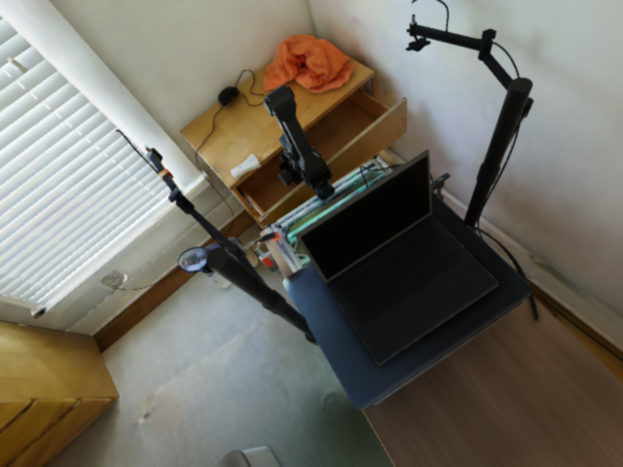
farther from camera (the laptop @ (405, 283) vs the orange towel @ (317, 68)): orange towel
the surface at (505, 223) distance from lens (metres): 1.56
front-most of the surface at (387, 283), the white remote @ (235, 171): surface at (387, 283)
greater camera distance (the surface at (137, 53), the surface at (93, 418)): surface at (93, 418)
nearest pick (the surface at (414, 332), the surface at (17, 361)): surface at (414, 332)
viewer distance to the surface at (472, 157) (metres): 1.43
distance from the white remote @ (235, 171) to the surface at (93, 418) (metres): 1.62
